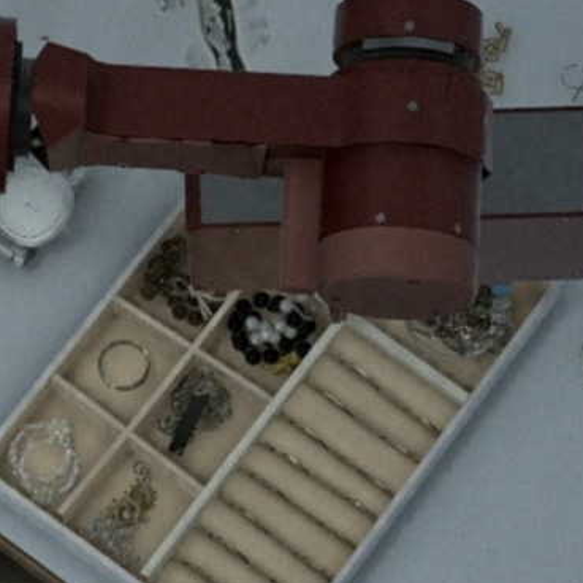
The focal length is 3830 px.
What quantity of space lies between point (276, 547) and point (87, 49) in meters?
0.242

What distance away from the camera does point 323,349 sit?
161.8 cm

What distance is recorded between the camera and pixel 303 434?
5.287 feet

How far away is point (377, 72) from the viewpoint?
1273mm

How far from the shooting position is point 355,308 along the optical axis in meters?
1.293

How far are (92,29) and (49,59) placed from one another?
1.358 ft

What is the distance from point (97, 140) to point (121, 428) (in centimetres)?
34.9

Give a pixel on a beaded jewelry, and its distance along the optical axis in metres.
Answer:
[297, 314], 1.621 metres

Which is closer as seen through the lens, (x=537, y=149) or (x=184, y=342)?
(x=537, y=149)

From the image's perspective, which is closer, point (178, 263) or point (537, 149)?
point (537, 149)

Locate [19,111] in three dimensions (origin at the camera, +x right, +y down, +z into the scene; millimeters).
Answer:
(-90, -60, 1273)

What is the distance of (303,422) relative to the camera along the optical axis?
1.612 metres

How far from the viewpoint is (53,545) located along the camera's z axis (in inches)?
63.55

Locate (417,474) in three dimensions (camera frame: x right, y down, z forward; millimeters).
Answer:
(53, 76, 1601)

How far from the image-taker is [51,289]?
5.404ft

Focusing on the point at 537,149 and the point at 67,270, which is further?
the point at 67,270

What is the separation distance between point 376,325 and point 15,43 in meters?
0.373

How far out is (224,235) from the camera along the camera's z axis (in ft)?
4.726
